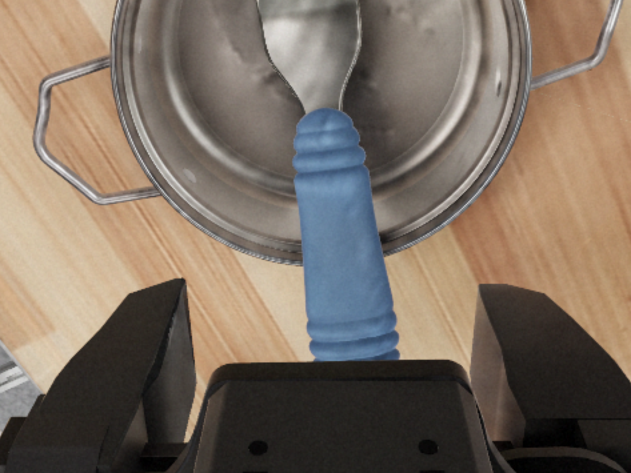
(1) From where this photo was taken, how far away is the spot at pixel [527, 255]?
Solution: 26.0 centimetres
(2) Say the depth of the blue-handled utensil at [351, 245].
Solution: 21.4 centimetres
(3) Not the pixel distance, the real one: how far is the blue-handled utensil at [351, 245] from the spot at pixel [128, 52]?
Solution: 6.9 centimetres
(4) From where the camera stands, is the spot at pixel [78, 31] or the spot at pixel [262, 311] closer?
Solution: the spot at pixel [78, 31]
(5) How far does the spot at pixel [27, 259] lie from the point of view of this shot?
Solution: 26.1 centimetres
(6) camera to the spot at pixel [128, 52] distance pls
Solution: 20.7 centimetres
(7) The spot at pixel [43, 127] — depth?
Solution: 21.7 centimetres
